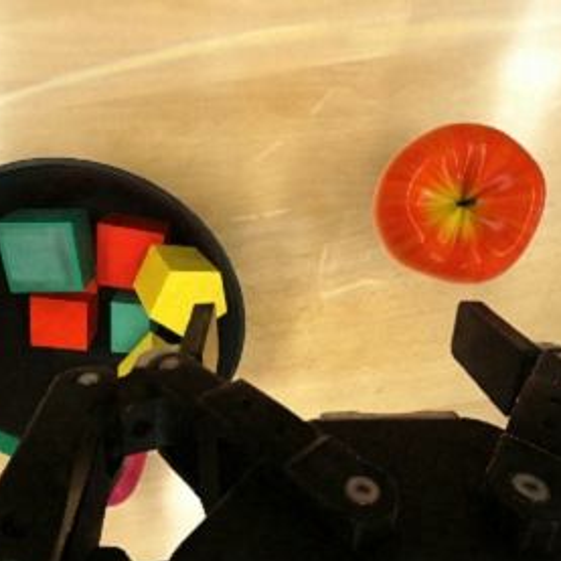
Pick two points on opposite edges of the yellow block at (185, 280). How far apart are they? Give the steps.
Physical size ≈ 4.2 cm
Edges: (142, 303), (214, 265)
Apparent size = √((214 - 142)² + (303 - 265)²) = 81 px
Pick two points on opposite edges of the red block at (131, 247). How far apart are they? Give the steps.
Physical size ≈ 4.1 cm
Edges: (126, 287), (136, 217)
Apparent size = √((136 - 126)² + (287 - 217)²) = 71 px
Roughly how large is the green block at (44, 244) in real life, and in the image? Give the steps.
Physical size ≈ 4.4 cm
Edges: (44, 208), (46, 291)
Apparent size = √((46 - 44)² + (291 - 208)²) = 83 px
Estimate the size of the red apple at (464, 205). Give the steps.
Physical size ≈ 7.5 cm
Edges: (386, 166), (532, 239)
Apparent size = √((532 - 386)² + (239 - 166)²) = 163 px
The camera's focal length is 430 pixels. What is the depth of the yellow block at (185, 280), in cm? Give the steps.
Depth = focal length · physical size / apparent size = 430 · 4.2 / 81 = 22.3 cm
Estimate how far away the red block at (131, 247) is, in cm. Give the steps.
Depth = focal length · physical size / apparent size = 430 · 4.1 / 71 = 24.8 cm
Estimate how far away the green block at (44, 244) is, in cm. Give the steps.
Depth = focal length · physical size / apparent size = 430 · 4.4 / 83 = 22.8 cm
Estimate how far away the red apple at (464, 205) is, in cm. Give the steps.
Depth = focal length · physical size / apparent size = 430 · 7.5 / 163 = 19.8 cm
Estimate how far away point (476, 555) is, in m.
0.062
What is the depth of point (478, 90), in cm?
25.2
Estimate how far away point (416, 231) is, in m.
0.199
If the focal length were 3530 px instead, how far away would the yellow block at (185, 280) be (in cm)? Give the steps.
Depth = focal length · physical size / apparent size = 3530 · 4.2 / 81 = 183.0 cm
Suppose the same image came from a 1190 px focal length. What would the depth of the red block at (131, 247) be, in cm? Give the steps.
Depth = focal length · physical size / apparent size = 1190 · 4.1 / 71 = 68.7 cm
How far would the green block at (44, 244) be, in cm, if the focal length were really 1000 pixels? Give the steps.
Depth = focal length · physical size / apparent size = 1000 · 4.4 / 83 = 53.0 cm
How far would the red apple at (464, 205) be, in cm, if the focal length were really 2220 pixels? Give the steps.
Depth = focal length · physical size / apparent size = 2220 · 7.5 / 163 = 102.1 cm
